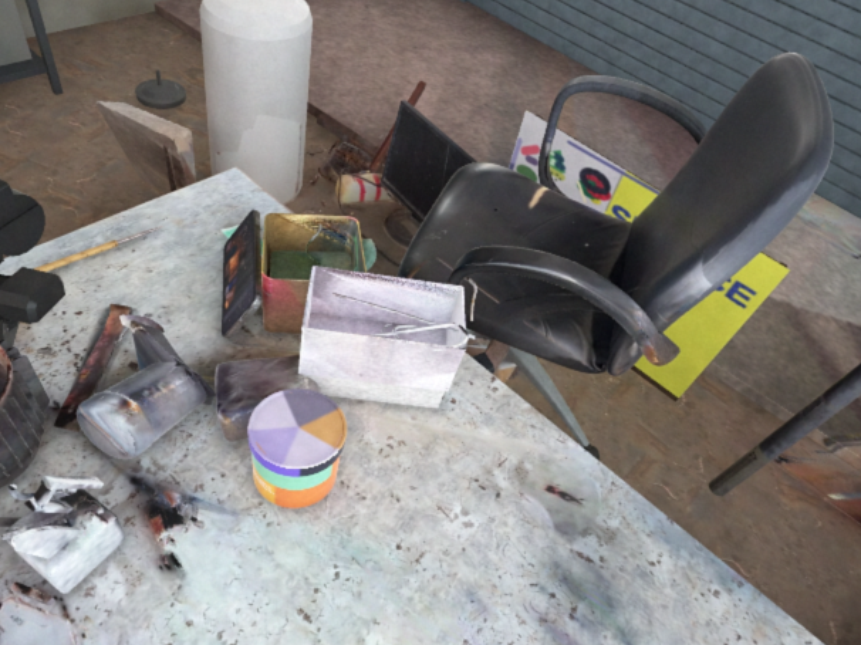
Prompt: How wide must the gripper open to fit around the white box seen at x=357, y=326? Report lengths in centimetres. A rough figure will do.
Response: 18 centimetres

